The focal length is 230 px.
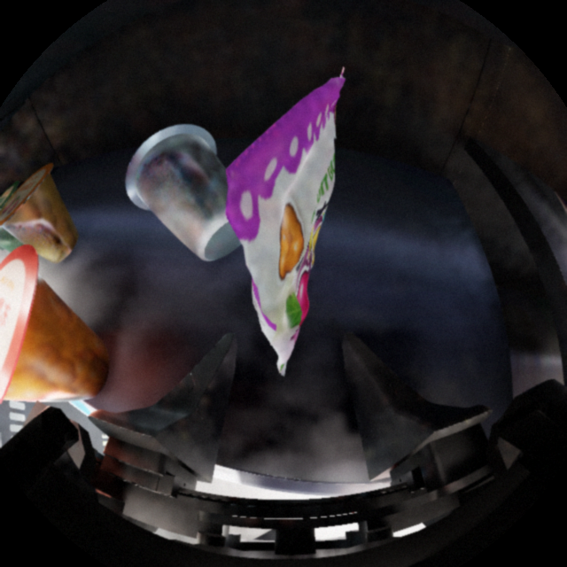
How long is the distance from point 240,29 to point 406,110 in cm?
21.8

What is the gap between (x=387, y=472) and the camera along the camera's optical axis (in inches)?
2.54

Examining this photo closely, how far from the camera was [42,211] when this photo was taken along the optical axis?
0.382ft

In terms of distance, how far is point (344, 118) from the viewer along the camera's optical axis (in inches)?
9.01

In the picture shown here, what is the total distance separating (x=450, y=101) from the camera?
0.532ft

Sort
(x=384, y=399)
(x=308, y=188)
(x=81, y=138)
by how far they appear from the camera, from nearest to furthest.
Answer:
(x=308, y=188) < (x=384, y=399) < (x=81, y=138)

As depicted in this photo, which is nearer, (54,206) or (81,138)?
(54,206)

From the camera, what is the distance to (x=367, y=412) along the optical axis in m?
0.08

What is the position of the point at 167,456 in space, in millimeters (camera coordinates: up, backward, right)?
(-54, -51, -36)

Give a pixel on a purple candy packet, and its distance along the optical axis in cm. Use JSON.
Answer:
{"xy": [302, 146], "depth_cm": 3.2}

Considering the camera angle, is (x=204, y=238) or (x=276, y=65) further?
(x=276, y=65)

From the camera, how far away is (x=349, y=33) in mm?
130

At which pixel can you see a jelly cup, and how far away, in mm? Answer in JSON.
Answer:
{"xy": [45, 207], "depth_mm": 118}

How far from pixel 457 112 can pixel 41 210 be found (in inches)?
18.11

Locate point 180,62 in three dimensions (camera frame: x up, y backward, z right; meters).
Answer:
(0.279, -0.172, -0.130)

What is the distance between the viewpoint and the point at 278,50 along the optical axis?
0.531 feet

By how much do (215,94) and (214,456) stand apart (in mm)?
355

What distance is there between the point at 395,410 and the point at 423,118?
314 mm

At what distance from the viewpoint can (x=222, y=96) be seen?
0.721ft
